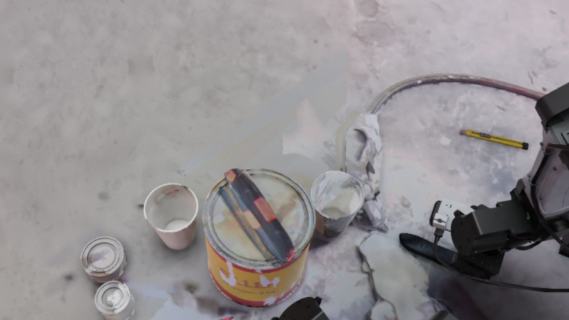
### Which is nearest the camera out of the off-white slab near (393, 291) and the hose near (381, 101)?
off-white slab

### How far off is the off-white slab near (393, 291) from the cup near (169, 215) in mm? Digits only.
414

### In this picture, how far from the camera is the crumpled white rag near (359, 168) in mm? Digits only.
1173

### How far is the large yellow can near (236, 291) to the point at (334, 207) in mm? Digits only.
257

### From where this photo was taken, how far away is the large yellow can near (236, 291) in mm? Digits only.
1023

